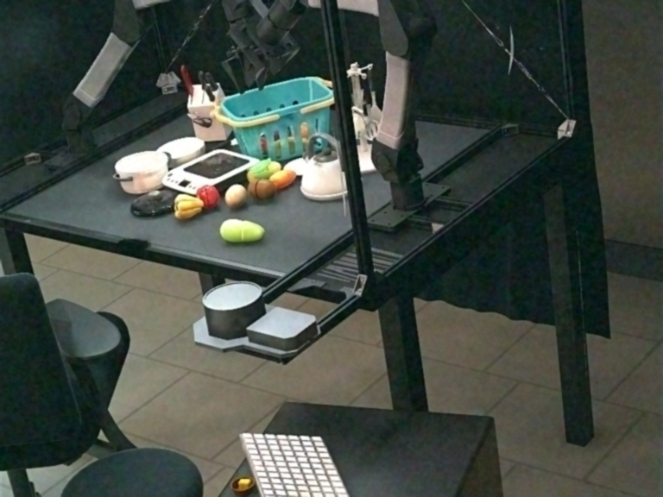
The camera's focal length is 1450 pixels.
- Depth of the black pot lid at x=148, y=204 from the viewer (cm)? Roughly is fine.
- Roughly 305 centimeters from the viewpoint.
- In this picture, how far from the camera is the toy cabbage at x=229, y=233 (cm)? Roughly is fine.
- Approximately 284 centimeters.
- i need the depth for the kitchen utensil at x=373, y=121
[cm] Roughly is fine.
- It's about 309 centimeters away.
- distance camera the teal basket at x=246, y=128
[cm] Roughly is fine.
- The depth is 313 centimeters.
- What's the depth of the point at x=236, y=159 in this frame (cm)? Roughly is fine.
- Somewhere near 317 centimeters.
